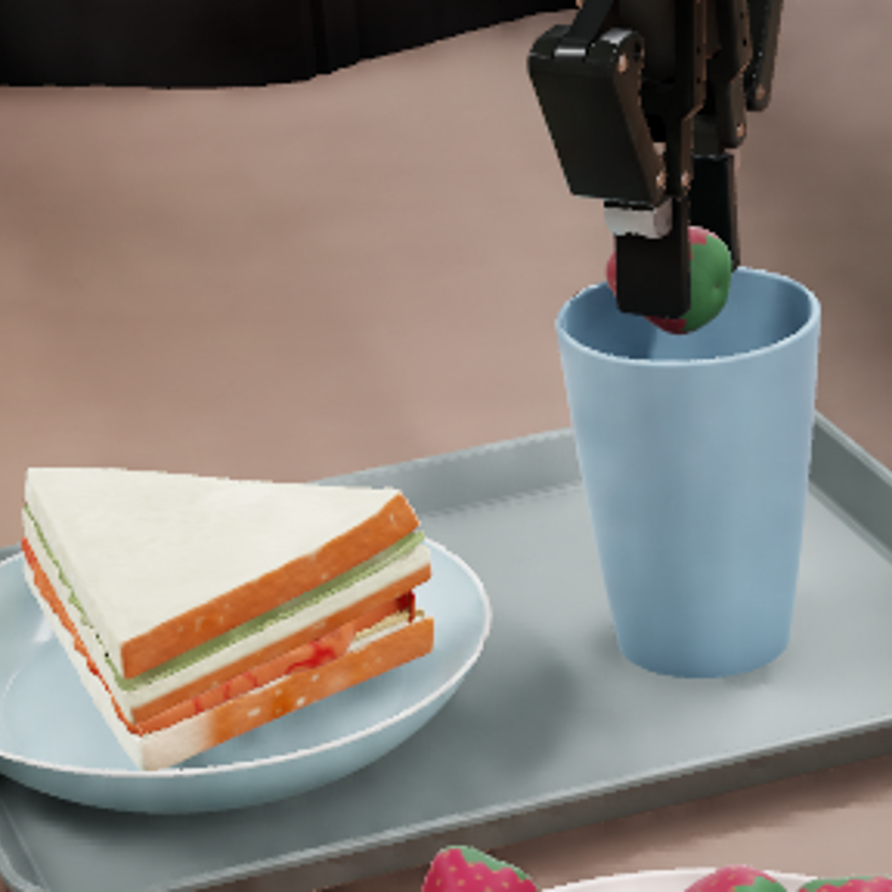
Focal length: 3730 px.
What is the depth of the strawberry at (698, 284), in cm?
113.7
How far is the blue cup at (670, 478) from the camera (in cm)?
114.9
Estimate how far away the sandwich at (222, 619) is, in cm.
117.8
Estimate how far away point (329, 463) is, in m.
1.37
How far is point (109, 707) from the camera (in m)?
1.14
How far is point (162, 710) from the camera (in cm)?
111.0
